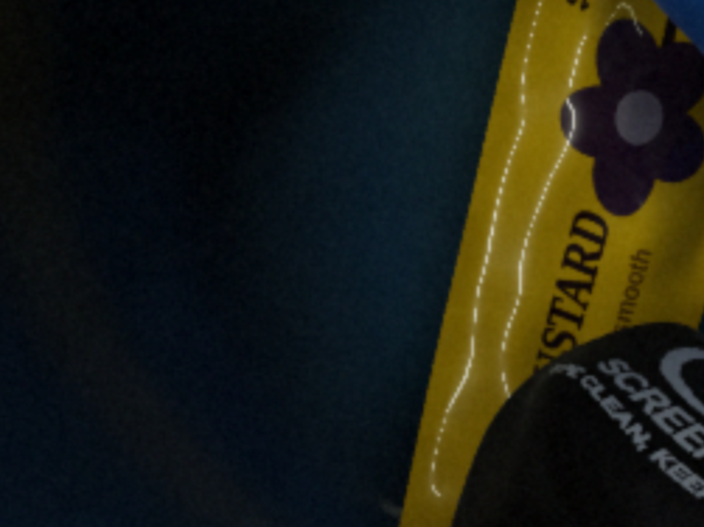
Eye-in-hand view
Input: What's the distance from my viewpoint to pixel [542, 169]? Spell it out.
Output: one hundred ninety-seven millimetres
Input: From where this photo was taken, how far away is pixel [180, 264]? Spell it out.
Output: two hundred eleven millimetres
Input: How far are pixel [542, 169] and pixel [497, 166] from each other? Spell it out.
Output: seven millimetres
Input: Quick one: depth of pixel [497, 166]? Spell it out.
Output: two hundred one millimetres
